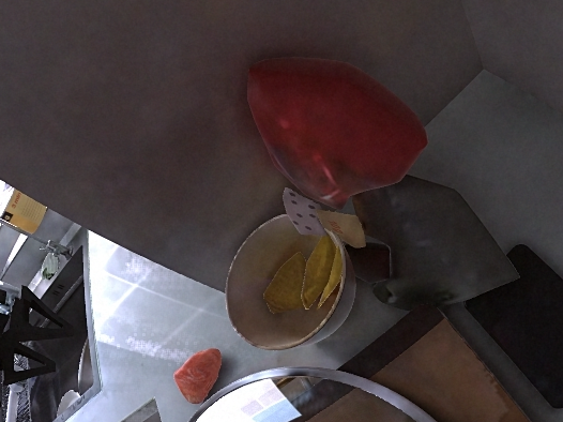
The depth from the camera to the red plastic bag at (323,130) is 23cm.
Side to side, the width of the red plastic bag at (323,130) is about 13cm.
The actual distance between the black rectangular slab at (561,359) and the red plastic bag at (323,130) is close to 25cm.
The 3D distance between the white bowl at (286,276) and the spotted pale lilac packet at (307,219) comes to 6cm.
